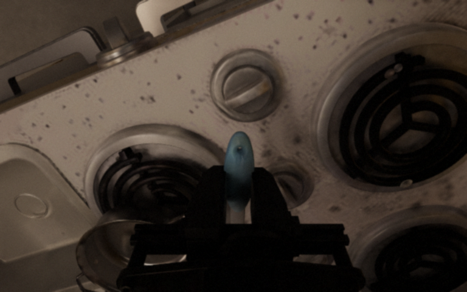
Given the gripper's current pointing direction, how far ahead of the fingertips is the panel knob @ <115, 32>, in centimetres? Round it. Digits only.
10

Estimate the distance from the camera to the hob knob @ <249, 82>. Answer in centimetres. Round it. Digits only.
20

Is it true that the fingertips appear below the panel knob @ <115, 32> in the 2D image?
yes

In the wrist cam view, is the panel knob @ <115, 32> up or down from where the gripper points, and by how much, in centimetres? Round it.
up: 7

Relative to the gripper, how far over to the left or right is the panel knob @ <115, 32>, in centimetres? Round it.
left: 9

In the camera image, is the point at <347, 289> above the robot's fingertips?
no

